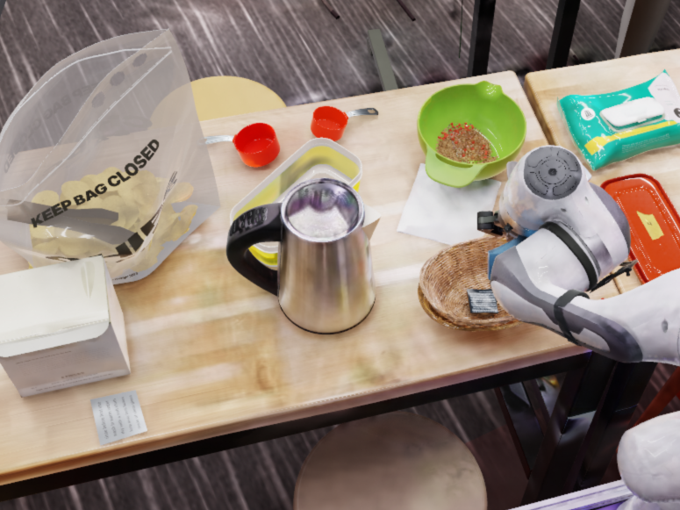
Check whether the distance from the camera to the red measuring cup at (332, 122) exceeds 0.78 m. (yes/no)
Yes
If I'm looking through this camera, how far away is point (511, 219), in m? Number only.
1.32
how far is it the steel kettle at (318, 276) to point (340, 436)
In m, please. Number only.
0.46
